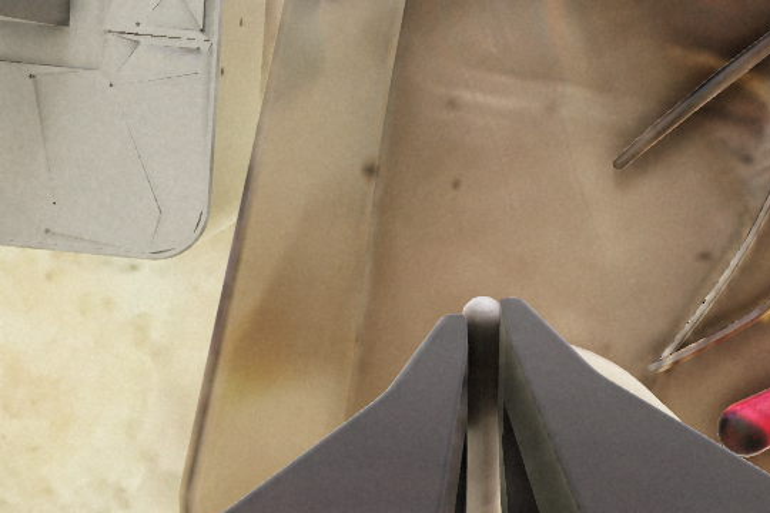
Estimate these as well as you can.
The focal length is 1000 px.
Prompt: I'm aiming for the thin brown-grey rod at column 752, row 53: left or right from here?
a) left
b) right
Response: b

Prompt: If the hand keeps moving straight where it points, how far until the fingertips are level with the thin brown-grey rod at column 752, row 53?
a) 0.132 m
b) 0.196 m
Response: b

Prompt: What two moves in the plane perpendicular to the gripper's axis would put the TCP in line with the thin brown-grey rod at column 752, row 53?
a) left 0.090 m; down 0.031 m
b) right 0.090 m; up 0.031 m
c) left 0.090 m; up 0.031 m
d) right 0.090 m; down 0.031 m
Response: d

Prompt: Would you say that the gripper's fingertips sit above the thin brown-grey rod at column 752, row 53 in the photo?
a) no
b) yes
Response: a

